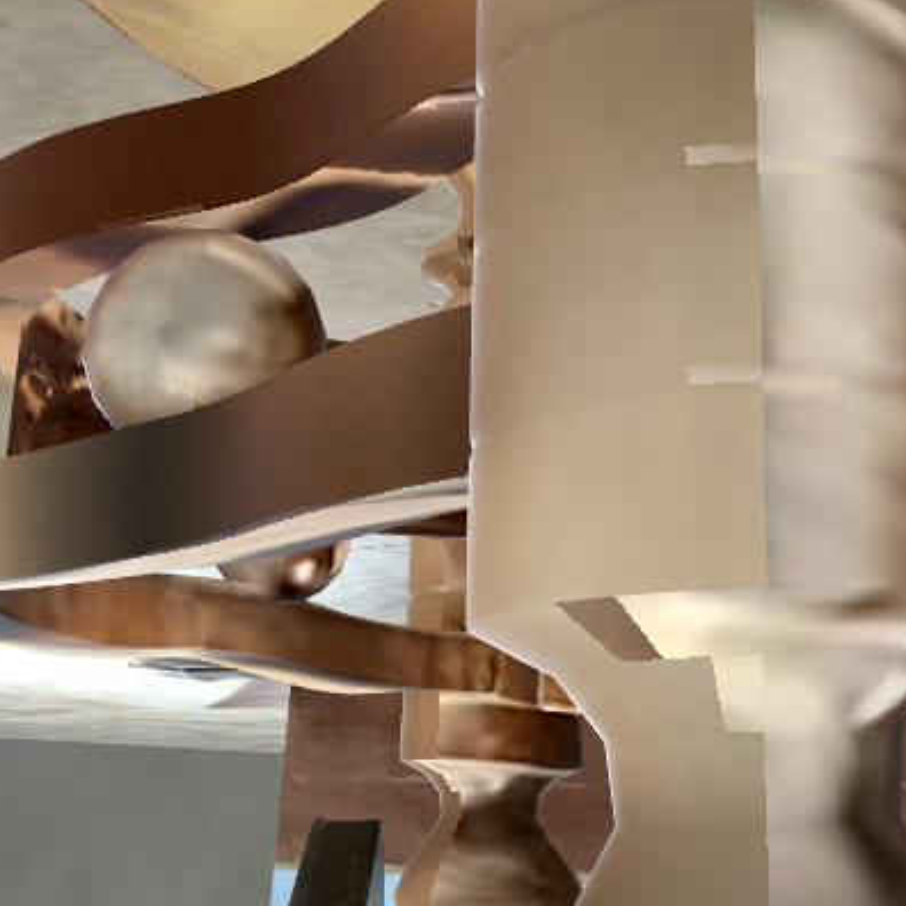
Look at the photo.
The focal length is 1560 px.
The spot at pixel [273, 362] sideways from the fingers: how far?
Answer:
Left by 7.5 centimetres
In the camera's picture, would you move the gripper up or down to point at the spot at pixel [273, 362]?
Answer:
Up
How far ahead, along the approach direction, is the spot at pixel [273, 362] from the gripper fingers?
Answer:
12.5 centimetres
